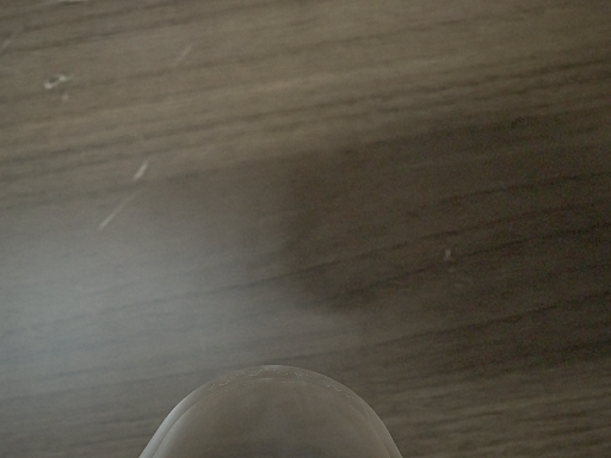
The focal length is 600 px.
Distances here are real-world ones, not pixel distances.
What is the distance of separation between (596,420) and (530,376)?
0.025 meters

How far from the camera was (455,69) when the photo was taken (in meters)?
0.177

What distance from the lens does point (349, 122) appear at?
0.177 m

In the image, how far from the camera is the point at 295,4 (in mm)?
175

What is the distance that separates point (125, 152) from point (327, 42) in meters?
0.067

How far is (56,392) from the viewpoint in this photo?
0.177m

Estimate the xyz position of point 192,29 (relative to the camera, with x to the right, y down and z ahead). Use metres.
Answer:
(-0.033, -0.058, 0.174)

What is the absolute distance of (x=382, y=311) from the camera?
0.179 metres

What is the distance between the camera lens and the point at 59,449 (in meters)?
0.178

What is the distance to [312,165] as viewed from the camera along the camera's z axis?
0.177 m

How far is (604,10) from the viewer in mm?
178

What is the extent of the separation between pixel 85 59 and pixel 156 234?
5.5 centimetres

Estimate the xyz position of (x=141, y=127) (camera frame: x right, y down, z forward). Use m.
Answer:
(-0.048, -0.030, 0.175)

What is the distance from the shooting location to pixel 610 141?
17.9cm

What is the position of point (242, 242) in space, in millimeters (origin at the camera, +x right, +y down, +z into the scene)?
(-19, 4, 177)

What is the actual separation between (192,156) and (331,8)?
0.194 ft

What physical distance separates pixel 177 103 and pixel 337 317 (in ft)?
0.259

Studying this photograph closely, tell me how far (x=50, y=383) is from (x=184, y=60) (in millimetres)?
103
